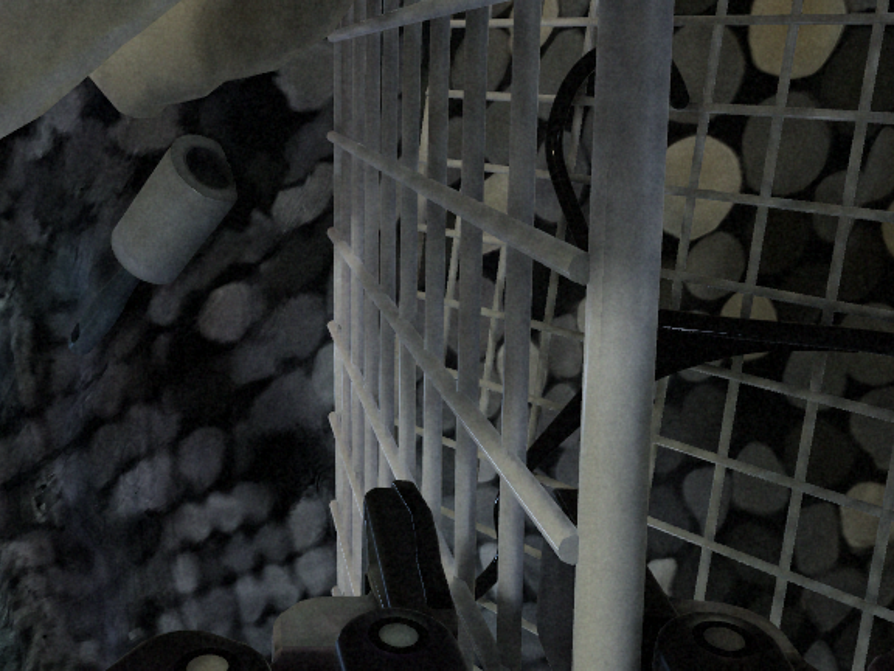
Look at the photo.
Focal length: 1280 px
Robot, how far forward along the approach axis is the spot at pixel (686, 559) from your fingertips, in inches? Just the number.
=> 14.4
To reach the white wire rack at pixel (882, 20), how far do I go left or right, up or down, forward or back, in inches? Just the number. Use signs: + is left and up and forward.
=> (-5.8, +2.4, +8.1)
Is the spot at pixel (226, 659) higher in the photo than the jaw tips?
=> no
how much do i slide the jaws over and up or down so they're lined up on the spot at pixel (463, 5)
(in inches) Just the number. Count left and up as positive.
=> (+0.1, +2.8)
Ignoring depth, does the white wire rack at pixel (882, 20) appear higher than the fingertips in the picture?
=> yes
